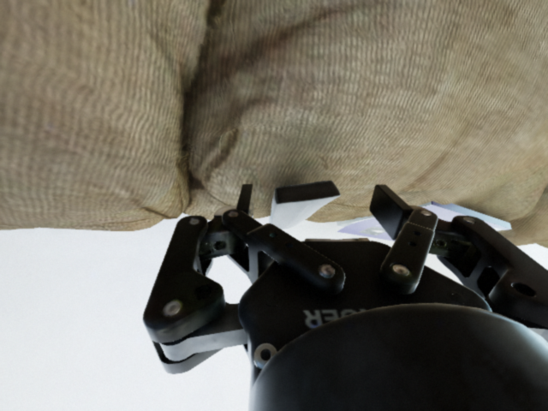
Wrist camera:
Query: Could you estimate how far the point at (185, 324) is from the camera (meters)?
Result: Roughly 0.066 m.
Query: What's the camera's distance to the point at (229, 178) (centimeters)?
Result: Roughly 18.5 cm.
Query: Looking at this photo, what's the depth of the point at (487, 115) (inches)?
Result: Roughly 7.7 in.
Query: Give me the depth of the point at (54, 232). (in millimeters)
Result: Roughly 310 mm.
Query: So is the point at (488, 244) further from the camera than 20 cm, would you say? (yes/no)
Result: No.
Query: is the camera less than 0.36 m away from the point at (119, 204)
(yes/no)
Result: Yes.
